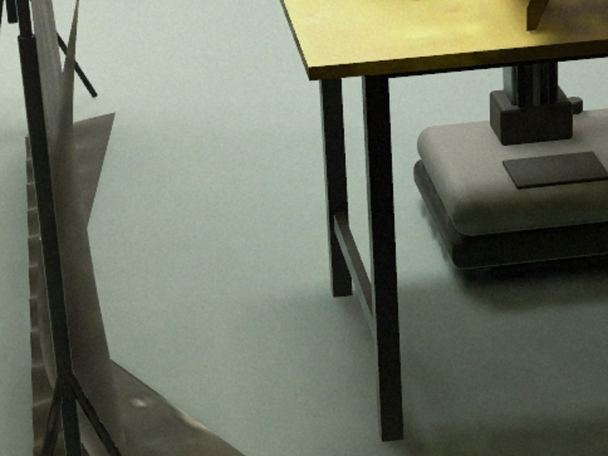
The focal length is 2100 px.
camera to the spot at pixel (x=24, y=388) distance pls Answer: 4.04 meters
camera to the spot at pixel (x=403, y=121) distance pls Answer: 5.23 meters
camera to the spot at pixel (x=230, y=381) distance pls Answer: 4.02 meters
